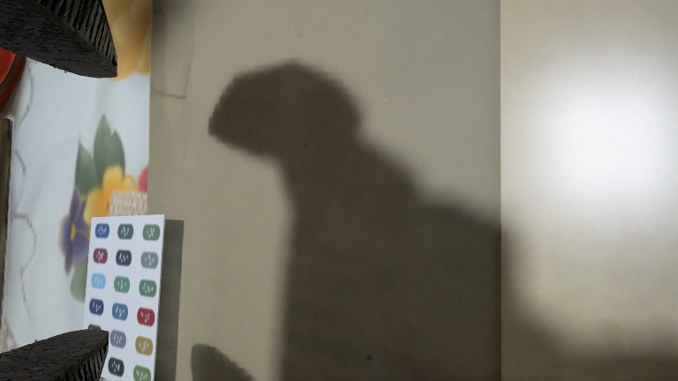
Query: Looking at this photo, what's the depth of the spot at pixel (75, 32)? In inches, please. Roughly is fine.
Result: 6 inches
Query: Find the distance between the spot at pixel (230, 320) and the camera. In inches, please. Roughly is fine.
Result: 8 inches
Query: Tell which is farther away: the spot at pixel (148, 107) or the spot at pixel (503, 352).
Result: the spot at pixel (148, 107)
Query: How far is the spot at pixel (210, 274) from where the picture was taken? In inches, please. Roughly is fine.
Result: 9 inches
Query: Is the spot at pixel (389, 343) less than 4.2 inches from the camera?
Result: nope
